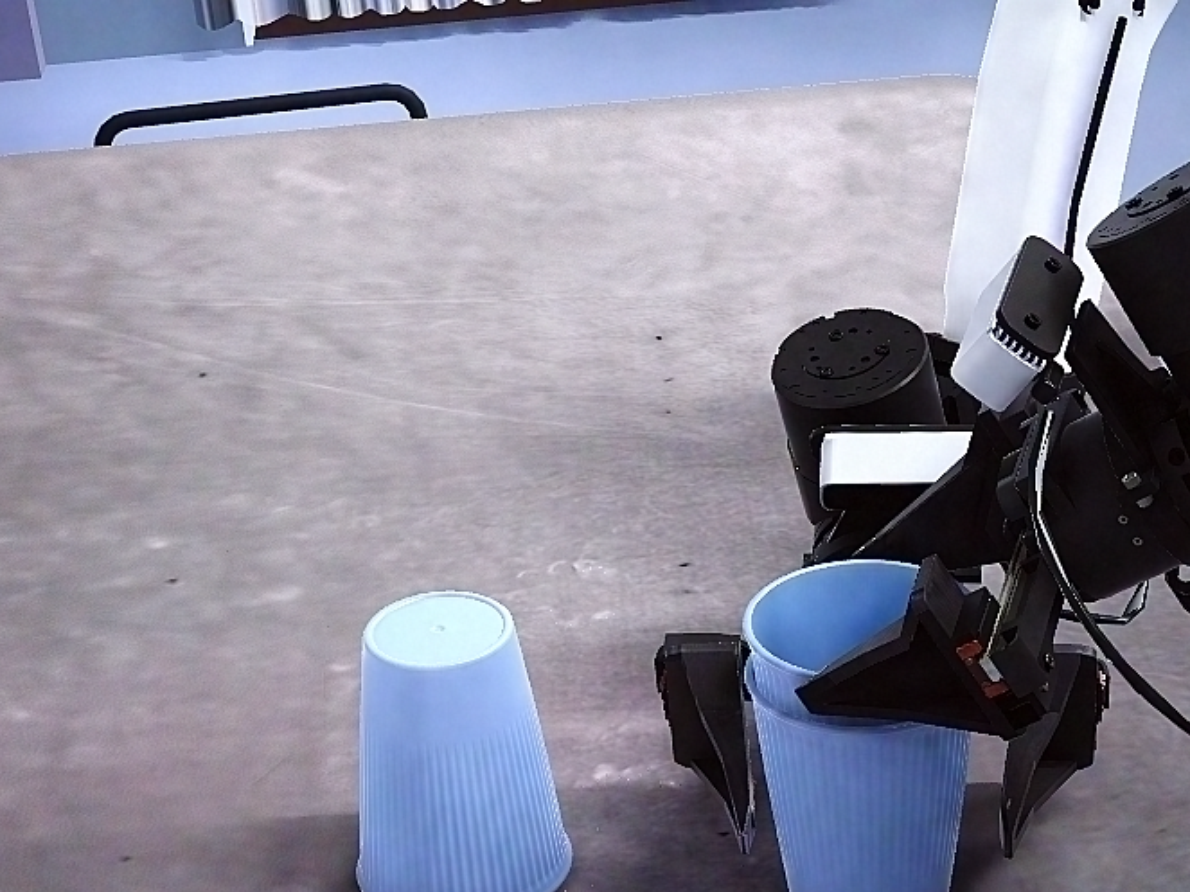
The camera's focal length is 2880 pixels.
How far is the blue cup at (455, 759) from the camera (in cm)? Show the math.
Physical size: about 7.0 cm
Edges: (359, 759), (547, 759)
Size in the image = 547 - 359 = 188 px
Depth = focal length * physical size / size in the image = 2880 * 7.0 / 188 = 107.2 cm
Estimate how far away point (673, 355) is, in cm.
149.7
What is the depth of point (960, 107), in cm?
177.6
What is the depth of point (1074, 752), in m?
1.087
